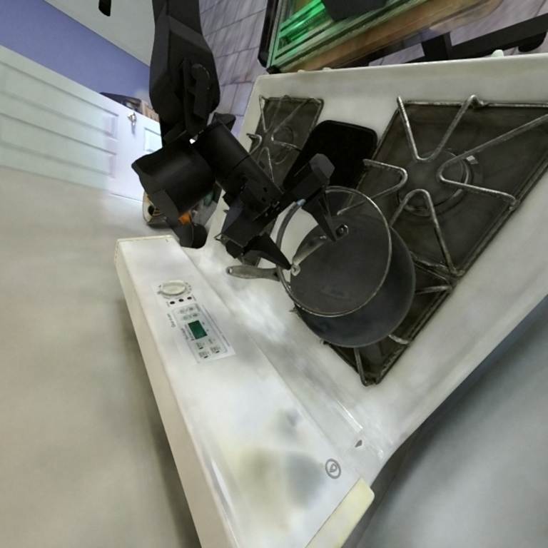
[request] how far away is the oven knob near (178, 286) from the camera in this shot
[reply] 0.50 m
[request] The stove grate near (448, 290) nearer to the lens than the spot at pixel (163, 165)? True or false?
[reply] false
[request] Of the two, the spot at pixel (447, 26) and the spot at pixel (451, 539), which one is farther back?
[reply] the spot at pixel (447, 26)
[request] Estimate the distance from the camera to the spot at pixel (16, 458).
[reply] 0.35 m
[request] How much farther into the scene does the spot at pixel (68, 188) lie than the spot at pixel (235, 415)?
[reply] 1.16 m
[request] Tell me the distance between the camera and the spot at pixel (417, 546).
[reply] 0.18 m
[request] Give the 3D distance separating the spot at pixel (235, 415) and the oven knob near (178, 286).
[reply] 0.30 m
